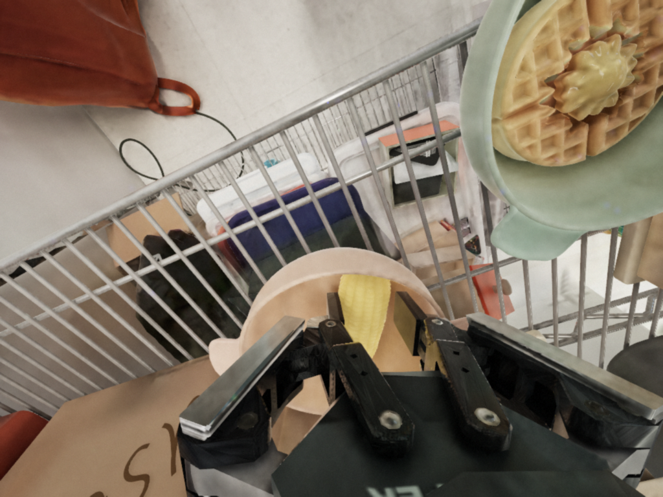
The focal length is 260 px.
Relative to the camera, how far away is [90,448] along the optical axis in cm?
19.1

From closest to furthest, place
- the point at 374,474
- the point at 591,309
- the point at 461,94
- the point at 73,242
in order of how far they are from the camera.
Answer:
the point at 374,474
the point at 461,94
the point at 591,309
the point at 73,242

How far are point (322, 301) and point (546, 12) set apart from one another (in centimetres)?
18.1

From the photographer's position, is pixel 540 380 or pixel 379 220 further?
pixel 379 220

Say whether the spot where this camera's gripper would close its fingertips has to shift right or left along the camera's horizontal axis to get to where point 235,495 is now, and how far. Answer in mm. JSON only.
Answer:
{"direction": "left", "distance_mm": 46}

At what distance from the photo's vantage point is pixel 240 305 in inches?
24.28

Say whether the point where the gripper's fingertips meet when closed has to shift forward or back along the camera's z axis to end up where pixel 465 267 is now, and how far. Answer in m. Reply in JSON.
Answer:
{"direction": "forward", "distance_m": 0.022}

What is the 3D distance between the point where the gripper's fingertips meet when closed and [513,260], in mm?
117

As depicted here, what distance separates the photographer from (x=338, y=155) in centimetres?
54.4

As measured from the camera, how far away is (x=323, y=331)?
0.379 ft

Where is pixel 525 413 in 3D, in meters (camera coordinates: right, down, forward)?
(0.075, 0.063, 0.102)

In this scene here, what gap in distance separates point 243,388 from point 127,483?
157mm

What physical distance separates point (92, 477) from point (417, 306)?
0.233 meters

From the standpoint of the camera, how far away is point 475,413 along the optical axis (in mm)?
70

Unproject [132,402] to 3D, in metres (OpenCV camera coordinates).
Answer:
(-0.160, 0.124, 0.213)

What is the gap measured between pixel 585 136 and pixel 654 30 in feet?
0.131

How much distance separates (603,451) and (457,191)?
1.948 ft

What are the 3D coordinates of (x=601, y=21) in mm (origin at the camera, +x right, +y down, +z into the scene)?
(104, -87, 101)

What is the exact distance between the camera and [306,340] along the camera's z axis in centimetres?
11.9

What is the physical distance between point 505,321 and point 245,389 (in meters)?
0.221

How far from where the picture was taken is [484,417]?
0.068 metres

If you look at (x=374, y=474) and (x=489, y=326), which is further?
(x=489, y=326)

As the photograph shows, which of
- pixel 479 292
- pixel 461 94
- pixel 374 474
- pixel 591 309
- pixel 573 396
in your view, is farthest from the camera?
pixel 479 292

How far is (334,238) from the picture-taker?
0.580 feet

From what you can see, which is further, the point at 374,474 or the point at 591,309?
the point at 591,309

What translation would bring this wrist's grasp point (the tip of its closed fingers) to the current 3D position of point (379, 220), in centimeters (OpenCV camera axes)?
(9.3, -10.2, 46.1)

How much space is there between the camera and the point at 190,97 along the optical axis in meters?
0.739
